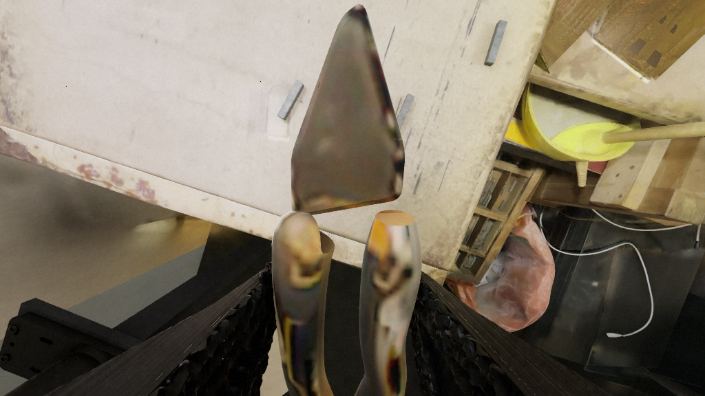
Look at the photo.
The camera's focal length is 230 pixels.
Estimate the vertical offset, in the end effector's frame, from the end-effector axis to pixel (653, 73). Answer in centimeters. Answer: 8.7 cm up
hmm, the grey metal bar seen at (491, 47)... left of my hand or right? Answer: right
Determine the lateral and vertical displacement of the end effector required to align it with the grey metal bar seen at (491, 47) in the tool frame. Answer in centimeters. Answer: 8.2 cm to the right; 9.3 cm up
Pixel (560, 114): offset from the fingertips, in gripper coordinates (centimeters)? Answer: 27.2 cm to the right; 4.3 cm up; 23.9 cm forward
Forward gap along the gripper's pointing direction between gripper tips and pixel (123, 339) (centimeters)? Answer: 10.5 cm
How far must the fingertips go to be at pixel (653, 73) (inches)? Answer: 14.8 in
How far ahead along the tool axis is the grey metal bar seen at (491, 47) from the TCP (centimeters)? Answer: 7.9 cm
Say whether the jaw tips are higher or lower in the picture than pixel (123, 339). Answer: higher
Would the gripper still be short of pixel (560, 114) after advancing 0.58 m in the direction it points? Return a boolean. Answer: false
